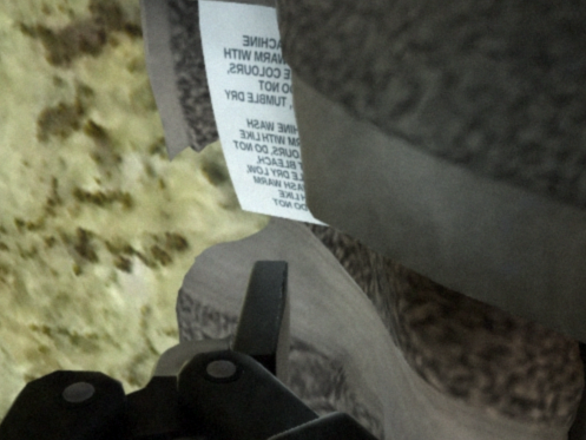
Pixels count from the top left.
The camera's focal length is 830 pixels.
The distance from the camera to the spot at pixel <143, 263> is 237 mm.
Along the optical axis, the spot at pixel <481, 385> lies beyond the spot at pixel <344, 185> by 22 mm.
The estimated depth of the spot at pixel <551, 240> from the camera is 110 mm.
